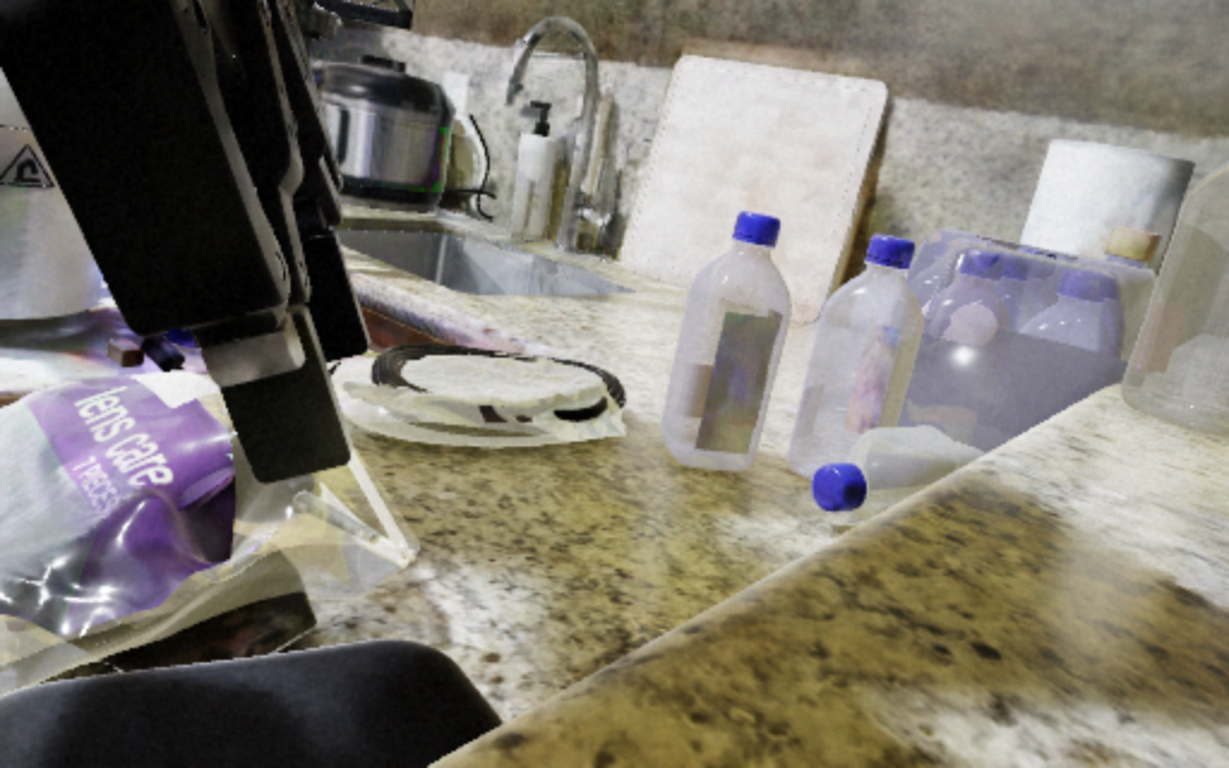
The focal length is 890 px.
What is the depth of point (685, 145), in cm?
141.4
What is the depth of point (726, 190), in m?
1.369
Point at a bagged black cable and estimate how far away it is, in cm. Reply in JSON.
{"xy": [500, 409], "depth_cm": 58.5}
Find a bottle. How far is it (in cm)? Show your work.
Pixel: (841, 366)
Edges: (809, 361), (907, 386)
Size in the image = √((907 - 809)² + (386 - 361)²) = 101 px
Actual size ≈ 7.1 cm
Distance = focal length · actual size / size in the image = 890 · 7.1 / 101 = 62.6 cm
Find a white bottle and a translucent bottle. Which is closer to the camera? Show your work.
White bottle: pixel (534, 162), depth ≈ 155.4 cm
Translucent bottle: pixel (742, 337), depth ≈ 59.8 cm
Comparison: 59.8 < 155.4
Closer to the camera: translucent bottle
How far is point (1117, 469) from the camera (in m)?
0.385
